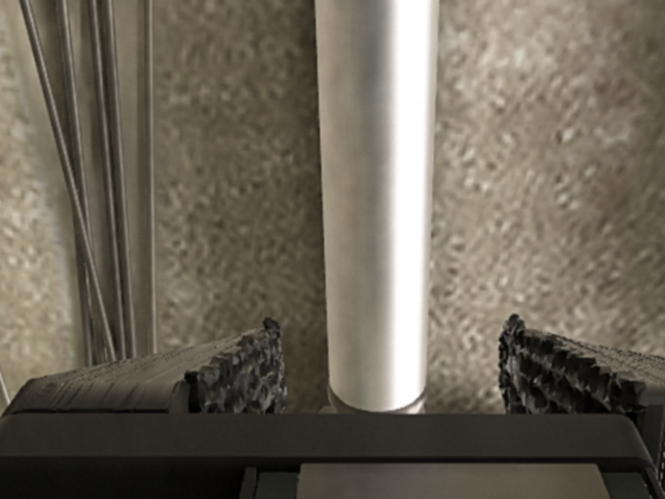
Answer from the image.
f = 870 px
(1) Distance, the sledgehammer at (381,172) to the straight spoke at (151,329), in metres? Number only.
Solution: 0.081
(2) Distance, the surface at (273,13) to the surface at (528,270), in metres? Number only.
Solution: 0.088
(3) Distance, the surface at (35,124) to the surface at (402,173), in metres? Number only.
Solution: 0.082
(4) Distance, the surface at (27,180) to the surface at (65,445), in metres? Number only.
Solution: 0.123
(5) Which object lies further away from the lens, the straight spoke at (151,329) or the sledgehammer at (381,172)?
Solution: straight spoke
